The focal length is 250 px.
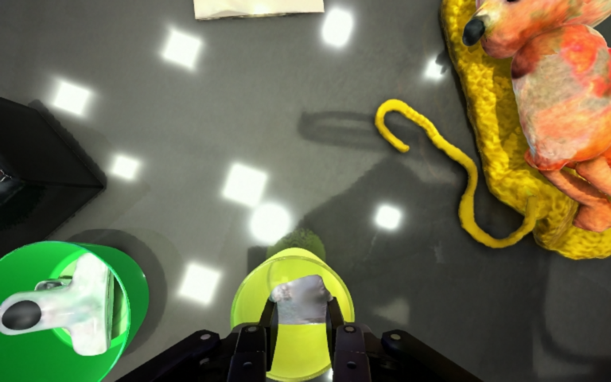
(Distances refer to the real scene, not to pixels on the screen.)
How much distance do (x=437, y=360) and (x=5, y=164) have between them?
0.882 feet

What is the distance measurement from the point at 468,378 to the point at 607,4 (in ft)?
0.788

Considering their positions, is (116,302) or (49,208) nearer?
(49,208)

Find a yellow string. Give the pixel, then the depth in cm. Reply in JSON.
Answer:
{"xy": [448, 147], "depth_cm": 24.0}

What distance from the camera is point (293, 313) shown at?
149 millimetres

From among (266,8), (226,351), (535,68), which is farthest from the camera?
(266,8)

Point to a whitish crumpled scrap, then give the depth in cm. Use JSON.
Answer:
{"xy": [304, 294], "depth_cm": 14.1}

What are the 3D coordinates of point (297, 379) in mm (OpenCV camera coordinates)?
(-5, 116, 154)

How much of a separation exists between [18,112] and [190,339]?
0.261 m

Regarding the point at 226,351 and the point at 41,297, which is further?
the point at 41,297

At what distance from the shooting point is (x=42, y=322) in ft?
0.641

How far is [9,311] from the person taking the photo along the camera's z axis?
0.187 meters

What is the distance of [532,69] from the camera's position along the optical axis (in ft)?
0.559

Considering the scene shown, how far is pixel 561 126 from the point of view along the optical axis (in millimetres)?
165

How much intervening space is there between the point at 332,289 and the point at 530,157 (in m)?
0.189

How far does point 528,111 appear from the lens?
176mm

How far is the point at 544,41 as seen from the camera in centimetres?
16.5

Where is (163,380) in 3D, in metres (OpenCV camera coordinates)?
(-0.048, 0.063, 0.084)

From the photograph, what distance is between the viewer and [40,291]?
0.652 ft
